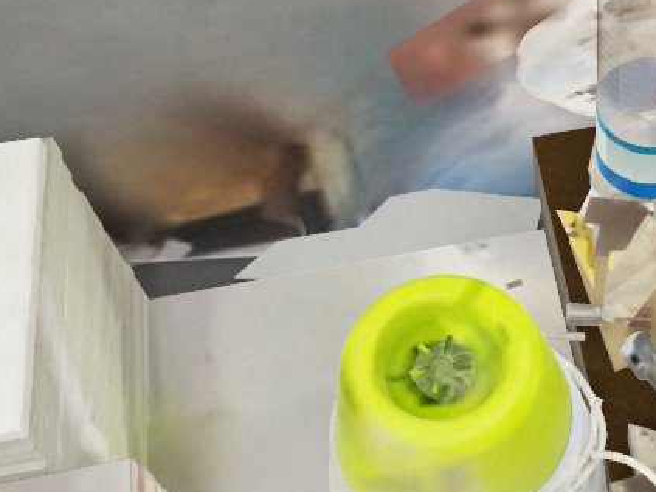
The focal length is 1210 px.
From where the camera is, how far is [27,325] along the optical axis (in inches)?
30.42

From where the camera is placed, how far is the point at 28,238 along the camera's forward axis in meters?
0.806

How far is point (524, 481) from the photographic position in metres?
0.720

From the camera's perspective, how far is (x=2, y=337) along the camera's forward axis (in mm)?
771

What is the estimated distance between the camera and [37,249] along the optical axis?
2.657ft

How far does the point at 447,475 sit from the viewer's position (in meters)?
0.692
